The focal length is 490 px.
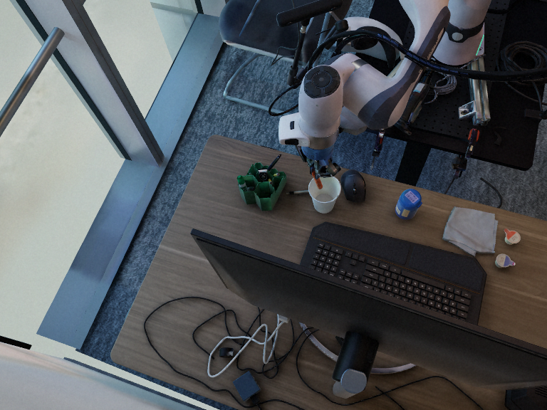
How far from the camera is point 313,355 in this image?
128.4cm

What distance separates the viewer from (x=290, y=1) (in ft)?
7.339

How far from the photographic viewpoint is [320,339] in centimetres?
130.0

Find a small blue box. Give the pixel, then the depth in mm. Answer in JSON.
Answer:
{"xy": [251, 386], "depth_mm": 1234}

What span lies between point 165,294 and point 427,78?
1.019m

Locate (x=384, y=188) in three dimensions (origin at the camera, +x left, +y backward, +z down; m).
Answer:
(-0.330, -1.464, -0.050)

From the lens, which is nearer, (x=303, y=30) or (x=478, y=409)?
(x=478, y=409)

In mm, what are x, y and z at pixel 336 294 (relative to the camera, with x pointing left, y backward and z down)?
(-110, -863, 156)

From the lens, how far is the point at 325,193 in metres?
1.457

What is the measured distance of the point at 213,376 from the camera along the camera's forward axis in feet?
4.120

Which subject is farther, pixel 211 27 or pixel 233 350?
pixel 211 27

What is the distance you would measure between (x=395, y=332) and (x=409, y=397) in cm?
44.7

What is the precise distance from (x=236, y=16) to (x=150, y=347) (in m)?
1.561

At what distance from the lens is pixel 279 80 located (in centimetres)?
257.0

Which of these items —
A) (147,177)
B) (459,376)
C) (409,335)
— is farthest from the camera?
(147,177)

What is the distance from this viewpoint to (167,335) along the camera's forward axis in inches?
52.33

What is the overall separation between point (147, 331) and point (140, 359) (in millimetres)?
73

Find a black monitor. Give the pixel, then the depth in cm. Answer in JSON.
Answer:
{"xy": [347, 303], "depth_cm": 87.2}

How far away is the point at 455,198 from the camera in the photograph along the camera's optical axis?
1.437m
